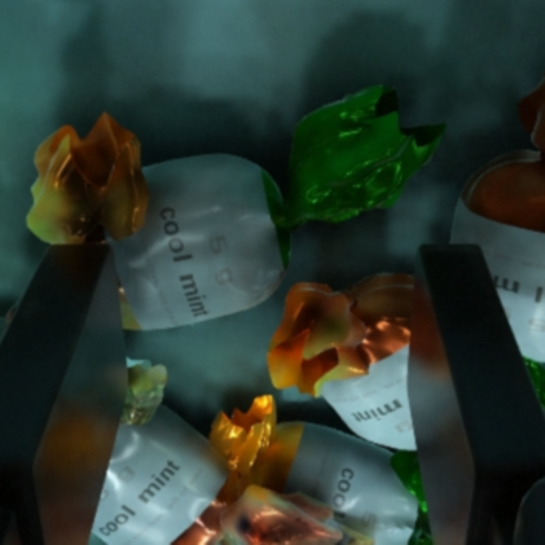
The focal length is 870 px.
[request] depth of the mint seen at 207,238
[reply] 10.6 cm.
[request] In a straight line, how far is point 162,22 from the fingertips?
[reply] 3.6 cm.
[request] How far should I advance the hand so its fingertips are level with point 312,371?
[reply] 0.6 cm.
[request] left/right distance from the fingertips to the mint seen at 207,238
[reply] Left: 0.7 cm.
[request] Which way and how far, horizontally and vertically, to line the fingers up with point 312,371?
[reply] Right: 0.6 cm; down: 1.4 cm.
